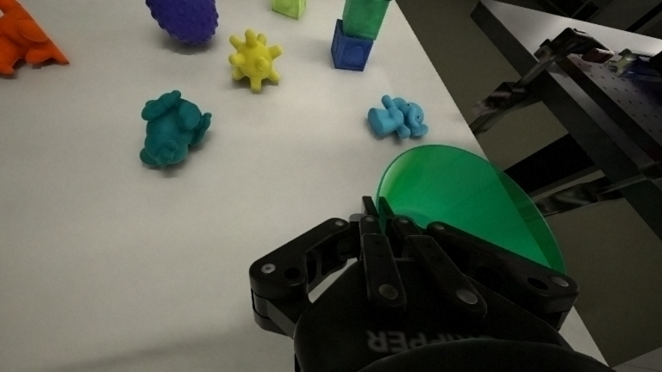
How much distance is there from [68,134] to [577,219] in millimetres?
2228

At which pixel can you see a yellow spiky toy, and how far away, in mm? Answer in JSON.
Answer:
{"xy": [248, 59], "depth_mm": 278}

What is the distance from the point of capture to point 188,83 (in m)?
0.293

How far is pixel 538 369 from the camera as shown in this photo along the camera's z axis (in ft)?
0.104

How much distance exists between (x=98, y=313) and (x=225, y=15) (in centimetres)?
45.9

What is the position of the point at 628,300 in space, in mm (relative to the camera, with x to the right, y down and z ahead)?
(1641, 629, 1176)

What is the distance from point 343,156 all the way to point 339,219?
0.178 m

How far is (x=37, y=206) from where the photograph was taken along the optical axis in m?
0.191

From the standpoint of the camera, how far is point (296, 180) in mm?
258

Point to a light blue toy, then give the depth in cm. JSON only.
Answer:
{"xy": [402, 120], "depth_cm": 31.5}

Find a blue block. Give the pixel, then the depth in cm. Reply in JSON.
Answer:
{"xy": [346, 52], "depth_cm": 35.3}

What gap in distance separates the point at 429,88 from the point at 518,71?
13.0 centimetres

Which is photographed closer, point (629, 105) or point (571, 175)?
point (629, 105)

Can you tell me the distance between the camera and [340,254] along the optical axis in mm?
119

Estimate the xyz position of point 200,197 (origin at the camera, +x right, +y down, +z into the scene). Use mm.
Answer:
(-137, 12, 225)

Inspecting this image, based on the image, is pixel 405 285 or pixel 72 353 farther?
pixel 72 353

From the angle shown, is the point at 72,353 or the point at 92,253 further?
the point at 92,253

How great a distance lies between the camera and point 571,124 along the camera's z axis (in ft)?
0.943

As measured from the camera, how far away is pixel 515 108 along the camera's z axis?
0.362 meters

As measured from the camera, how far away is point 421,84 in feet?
1.347
